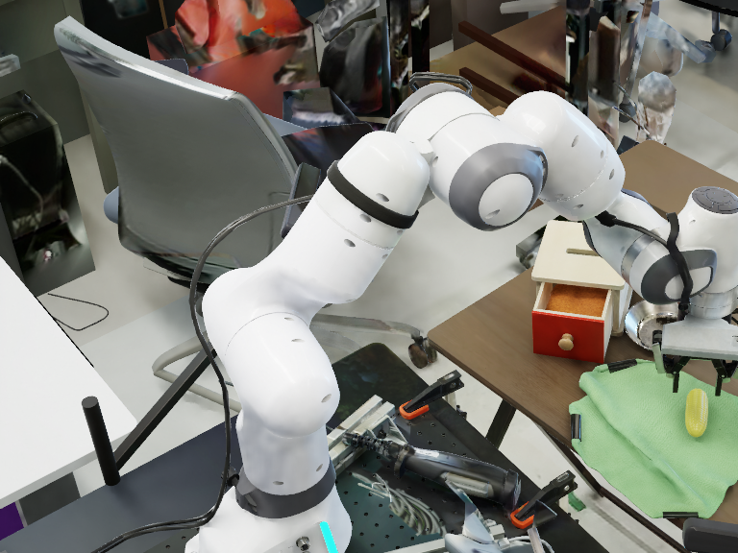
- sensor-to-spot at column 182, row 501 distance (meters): 2.0
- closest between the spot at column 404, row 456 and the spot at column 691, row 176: spot at column 404, row 456
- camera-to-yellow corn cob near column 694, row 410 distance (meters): 2.1
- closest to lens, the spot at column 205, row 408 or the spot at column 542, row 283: spot at column 542, row 283
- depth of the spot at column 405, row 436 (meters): 2.1
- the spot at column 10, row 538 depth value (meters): 2.0
